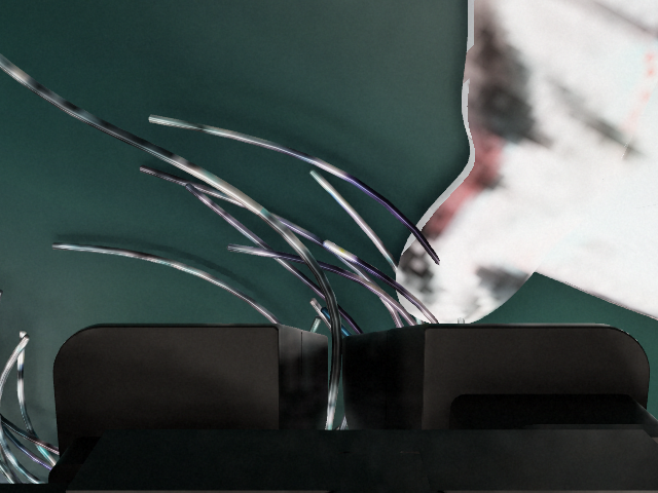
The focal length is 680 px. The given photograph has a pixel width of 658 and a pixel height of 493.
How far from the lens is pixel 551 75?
0.17 m

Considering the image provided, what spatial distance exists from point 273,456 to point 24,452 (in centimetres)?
24.9

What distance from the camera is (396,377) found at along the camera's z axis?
101mm

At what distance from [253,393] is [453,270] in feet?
0.41

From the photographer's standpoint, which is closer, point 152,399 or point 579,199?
point 152,399

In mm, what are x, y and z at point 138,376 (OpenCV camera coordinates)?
(-24, 17, 86)

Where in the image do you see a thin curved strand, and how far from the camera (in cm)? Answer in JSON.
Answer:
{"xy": [120, 134], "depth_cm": 13.1}

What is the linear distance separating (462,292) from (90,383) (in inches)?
5.45

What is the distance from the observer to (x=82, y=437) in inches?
3.45

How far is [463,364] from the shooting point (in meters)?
0.09

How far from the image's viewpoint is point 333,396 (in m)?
0.16

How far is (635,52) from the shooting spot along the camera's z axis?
165mm

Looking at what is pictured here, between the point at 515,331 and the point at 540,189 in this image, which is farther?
the point at 540,189

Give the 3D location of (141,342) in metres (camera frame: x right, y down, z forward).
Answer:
(-0.024, 0.012, 0.085)

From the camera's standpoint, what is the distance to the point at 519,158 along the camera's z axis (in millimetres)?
181

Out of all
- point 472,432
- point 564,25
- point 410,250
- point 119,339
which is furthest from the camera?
point 410,250

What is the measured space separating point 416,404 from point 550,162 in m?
0.11

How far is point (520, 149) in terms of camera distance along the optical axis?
18.0cm
